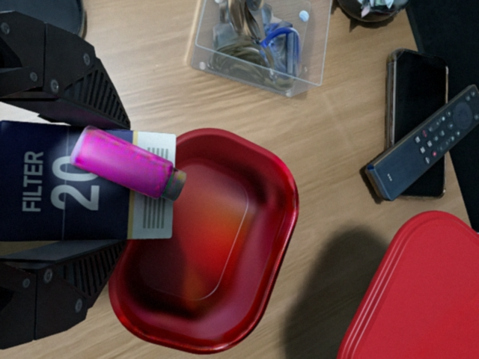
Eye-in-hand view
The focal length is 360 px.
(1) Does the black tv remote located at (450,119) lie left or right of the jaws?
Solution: Right.
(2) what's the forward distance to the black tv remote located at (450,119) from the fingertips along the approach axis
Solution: 221 mm.
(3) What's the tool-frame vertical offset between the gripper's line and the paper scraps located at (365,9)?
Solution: Up 174 mm.
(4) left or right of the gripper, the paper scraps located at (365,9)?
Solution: Right.
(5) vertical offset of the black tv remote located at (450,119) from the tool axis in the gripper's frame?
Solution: Up 73 mm.
